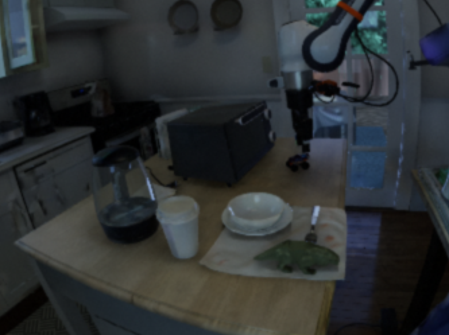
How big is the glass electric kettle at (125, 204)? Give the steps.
Actual span ≈ 22.4 cm
Edges: (111, 145), (134, 238)
Span in the image = √((134 - 111)² + (238 - 145)²) = 96 px
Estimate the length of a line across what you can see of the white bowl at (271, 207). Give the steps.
Actual span ≈ 13.3 cm
Edges: (227, 211), (283, 211)
Span in the image = 283 - 227 = 56 px
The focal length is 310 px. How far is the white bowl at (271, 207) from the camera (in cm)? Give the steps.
Distance from the camera = focal length × actual span / span in the image = 310 × 13.3 / 56 = 73.6 cm
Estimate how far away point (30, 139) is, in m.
1.92
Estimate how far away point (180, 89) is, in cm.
266.4
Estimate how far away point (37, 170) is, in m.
1.63
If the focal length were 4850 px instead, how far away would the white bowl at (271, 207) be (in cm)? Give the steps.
Distance from the camera = focal length × actual span / span in the image = 4850 × 13.3 / 56 = 1151.9 cm
